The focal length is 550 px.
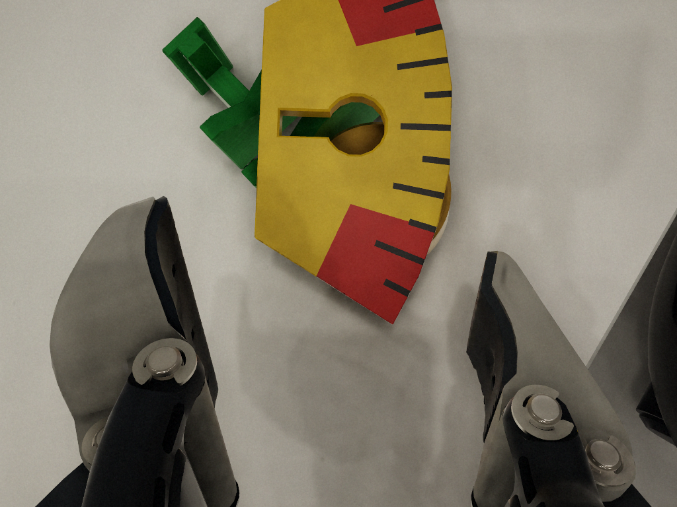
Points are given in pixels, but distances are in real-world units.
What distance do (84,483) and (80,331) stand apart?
0.024 m

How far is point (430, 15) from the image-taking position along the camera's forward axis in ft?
0.447

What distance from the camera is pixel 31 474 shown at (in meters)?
0.163

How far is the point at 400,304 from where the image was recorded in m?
0.134

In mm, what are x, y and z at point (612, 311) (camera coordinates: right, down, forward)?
(73, 16, 145)

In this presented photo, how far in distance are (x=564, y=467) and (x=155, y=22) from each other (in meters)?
0.179

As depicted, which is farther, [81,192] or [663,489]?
[663,489]

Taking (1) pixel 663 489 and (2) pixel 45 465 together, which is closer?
(2) pixel 45 465

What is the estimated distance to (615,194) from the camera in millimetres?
151

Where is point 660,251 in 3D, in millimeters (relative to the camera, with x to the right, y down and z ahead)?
(477, -2, 814)

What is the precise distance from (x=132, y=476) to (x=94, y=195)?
13.1cm

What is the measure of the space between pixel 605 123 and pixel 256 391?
12.5cm

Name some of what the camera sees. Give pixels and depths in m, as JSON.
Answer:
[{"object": "scale", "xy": [369, 60], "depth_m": 0.136}, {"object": "green bracket", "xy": [199, 40], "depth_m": 0.152}]

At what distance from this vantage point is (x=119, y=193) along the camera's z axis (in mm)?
175

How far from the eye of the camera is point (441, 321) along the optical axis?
152 mm

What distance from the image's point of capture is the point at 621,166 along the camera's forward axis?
0.498ft

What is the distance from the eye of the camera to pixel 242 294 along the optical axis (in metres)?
0.163

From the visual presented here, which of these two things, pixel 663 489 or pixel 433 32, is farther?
pixel 663 489
